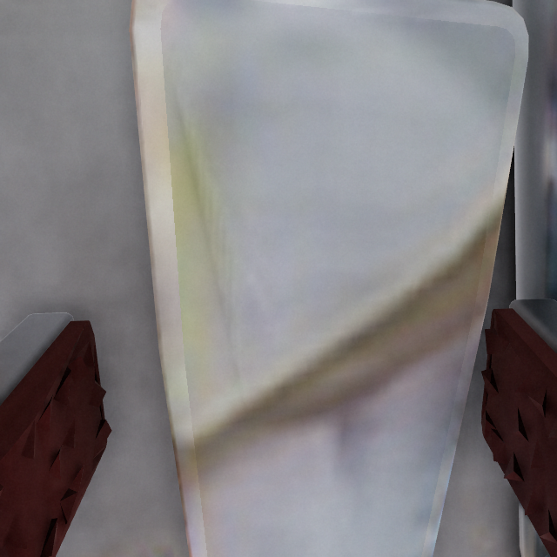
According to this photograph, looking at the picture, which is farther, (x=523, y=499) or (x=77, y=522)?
(x=77, y=522)

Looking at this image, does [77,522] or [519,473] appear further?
[77,522]

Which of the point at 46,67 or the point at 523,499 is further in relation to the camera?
the point at 46,67

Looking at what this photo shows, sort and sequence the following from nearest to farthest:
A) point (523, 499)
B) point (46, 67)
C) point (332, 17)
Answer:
point (332, 17)
point (523, 499)
point (46, 67)

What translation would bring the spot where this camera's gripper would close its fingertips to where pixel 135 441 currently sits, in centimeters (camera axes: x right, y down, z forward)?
(-2.4, 1.4, 2.4)

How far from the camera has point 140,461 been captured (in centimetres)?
9.7

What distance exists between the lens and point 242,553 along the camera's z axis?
64 mm

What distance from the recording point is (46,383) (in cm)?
5.7

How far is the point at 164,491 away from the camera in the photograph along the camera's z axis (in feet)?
0.323

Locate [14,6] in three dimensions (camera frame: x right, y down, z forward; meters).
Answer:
(-0.034, -0.035, 0.079)

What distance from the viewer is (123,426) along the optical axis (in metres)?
0.095

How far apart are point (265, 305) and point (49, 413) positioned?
0.024 meters

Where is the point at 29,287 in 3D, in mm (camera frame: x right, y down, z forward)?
(-37, 1, 89)

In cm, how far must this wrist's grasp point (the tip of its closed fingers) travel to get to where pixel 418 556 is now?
2.9

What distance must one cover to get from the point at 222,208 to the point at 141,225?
4.9 cm

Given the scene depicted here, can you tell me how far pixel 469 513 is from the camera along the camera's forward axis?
9.9cm

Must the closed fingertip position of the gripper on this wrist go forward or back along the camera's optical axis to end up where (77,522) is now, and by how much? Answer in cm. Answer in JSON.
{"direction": "forward", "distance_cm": 2.8}

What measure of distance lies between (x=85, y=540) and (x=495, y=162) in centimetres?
8.9

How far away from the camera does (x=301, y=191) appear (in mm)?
43

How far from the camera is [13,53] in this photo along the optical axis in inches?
3.17

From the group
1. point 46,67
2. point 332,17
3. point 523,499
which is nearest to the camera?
point 332,17

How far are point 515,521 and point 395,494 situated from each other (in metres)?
0.043

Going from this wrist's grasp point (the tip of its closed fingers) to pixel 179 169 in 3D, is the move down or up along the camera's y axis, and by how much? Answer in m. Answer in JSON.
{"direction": "up", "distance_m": 0.019}

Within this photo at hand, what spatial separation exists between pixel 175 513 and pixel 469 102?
8.0 centimetres

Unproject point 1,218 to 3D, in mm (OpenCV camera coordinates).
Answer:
(-39, -8, 87)

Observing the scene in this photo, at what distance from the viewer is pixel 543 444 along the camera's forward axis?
0.055m
